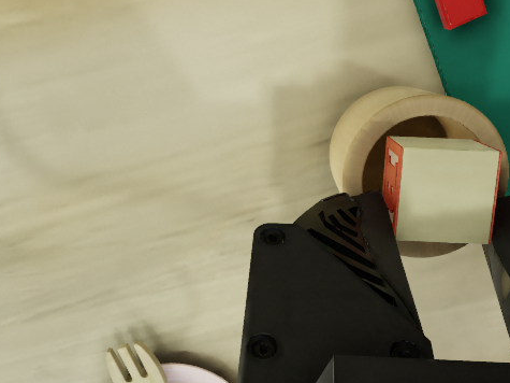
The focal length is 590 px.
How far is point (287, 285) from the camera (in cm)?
13.8
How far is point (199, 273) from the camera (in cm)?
28.9
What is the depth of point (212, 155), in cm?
26.6
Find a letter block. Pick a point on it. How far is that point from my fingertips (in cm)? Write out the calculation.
Where the fingertips would meet: at (430, 189), depth ≈ 20.0 cm
Letter block: at (452, 176), depth ≈ 17.7 cm
Ahead = object depth − fingertip depth = 17.7 − 20.0 = -2.3 cm
Right of the fingertips ≈ 0.1 cm
Down from the fingertips ≈ -0.3 cm
Total distance = √(ahead² + right² + down²) = √((-2.3)² + 0.1² + (-0.3)²) = 2.3 cm
